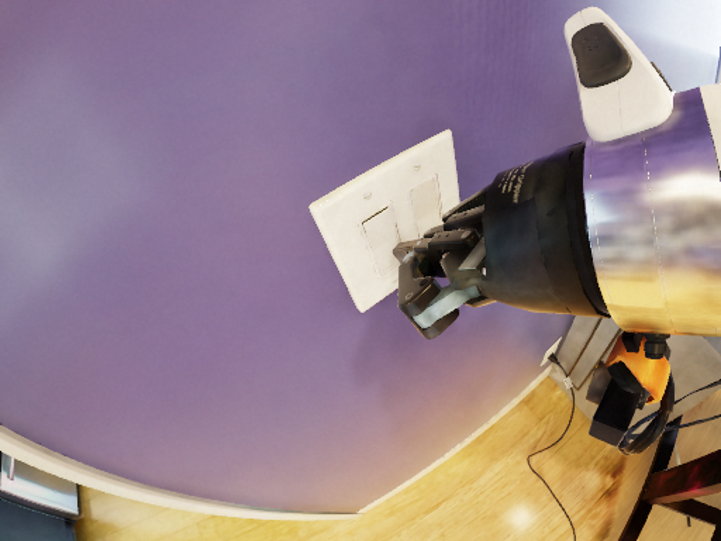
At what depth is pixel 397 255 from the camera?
10.38 inches

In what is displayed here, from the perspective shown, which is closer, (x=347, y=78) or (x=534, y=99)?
(x=347, y=78)

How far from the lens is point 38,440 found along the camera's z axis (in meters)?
0.19

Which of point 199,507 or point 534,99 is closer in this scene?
point 534,99

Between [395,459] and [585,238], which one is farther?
[395,459]

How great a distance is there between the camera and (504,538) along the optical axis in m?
0.85

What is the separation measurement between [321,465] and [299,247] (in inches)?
17.82

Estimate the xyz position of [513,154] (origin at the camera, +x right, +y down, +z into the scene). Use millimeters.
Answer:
(152, -116, 300)

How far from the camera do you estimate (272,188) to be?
0.20 metres

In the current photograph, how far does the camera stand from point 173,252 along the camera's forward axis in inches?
7.43

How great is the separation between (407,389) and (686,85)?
1109mm

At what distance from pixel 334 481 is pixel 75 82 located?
2.432 feet

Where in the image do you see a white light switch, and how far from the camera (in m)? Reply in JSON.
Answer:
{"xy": [328, 212], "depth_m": 0.224}

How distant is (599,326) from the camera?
76.4 centimetres

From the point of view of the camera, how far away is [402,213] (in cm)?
26.2

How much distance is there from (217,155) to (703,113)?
0.697ft

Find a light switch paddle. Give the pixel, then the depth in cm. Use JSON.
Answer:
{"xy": [382, 250], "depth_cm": 27.1}

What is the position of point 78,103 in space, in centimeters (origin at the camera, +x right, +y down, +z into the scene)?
(-14.0, -8.3, 11.1)

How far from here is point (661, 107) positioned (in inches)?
2.47
